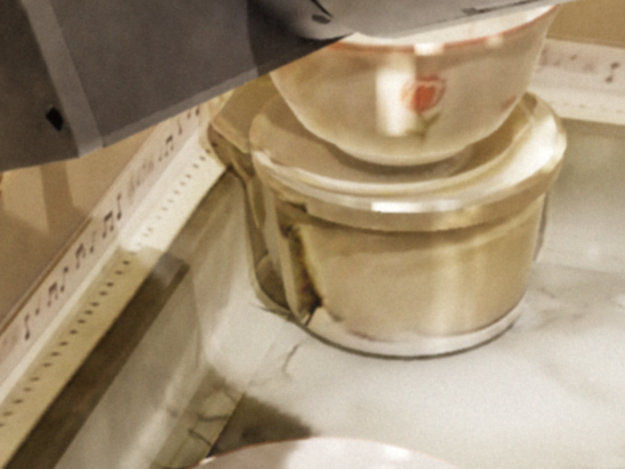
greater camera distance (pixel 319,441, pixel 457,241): Pixel 457,241.
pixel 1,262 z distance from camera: 60.1 centimetres.
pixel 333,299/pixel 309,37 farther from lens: Pixel 333,299.
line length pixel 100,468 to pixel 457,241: 14.5 centimetres.
